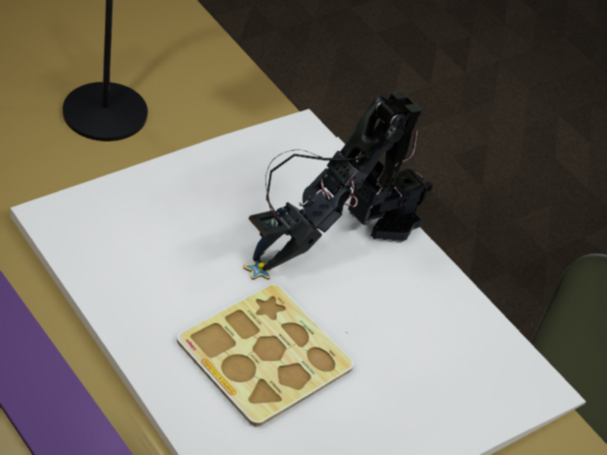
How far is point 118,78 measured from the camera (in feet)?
7.394

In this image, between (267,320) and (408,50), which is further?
(408,50)

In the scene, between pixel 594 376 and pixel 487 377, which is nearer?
pixel 487 377

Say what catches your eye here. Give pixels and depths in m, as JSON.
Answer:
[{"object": "wooden shape puzzle board", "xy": [273, 338], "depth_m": 1.872}]

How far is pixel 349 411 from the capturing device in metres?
1.808

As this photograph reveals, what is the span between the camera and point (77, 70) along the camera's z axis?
2.253 m

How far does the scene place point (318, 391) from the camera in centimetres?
182.5

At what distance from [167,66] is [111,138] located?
219 mm

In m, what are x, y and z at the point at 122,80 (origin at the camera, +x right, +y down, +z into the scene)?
(-0.309, -0.251, 2.251)

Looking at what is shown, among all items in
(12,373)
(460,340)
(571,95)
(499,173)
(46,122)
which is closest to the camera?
(12,373)

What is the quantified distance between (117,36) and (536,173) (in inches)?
54.79

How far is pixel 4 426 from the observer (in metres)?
1.736

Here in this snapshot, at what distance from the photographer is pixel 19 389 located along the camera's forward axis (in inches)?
69.70

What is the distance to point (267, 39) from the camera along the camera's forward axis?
11.754 feet

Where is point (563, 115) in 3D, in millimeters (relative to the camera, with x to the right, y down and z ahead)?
(697, -300, 3529)

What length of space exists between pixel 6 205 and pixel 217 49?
1.745ft

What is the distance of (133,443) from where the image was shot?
174.6 cm

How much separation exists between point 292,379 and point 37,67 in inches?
30.58
